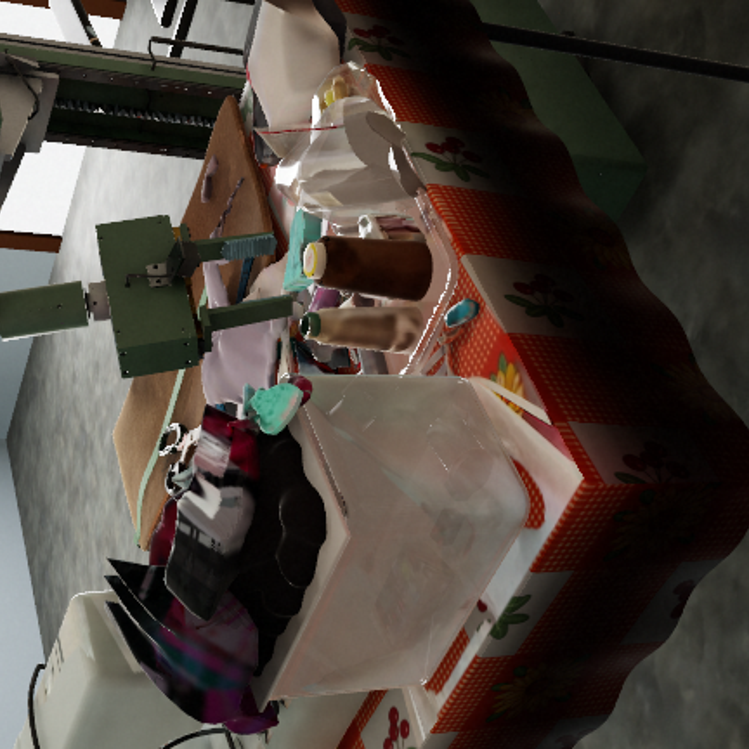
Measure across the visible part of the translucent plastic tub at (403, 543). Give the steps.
Actual size ≈ 28.7 cm
Edges: (376, 689), (422, 376)
Size in the image = √((422 - 376)² + (689 - 376)²) = 316 px
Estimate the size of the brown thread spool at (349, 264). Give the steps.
Actual size ≈ 12.0 cm
Edges: (303, 260), (431, 273)
Size in the image = √((431 - 303)² + (273 - 260)²) = 129 px
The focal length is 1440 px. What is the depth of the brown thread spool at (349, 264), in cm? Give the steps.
Distance from the camera = focal length × actual size / size in the image = 1440 × 12.0 / 129 = 134.0 cm
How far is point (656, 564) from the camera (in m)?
1.229
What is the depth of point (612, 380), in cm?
122.8
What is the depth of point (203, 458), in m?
1.203
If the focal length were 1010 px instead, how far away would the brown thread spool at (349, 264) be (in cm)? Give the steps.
Distance from the camera = focal length × actual size / size in the image = 1010 × 12.0 / 129 = 94.0 cm
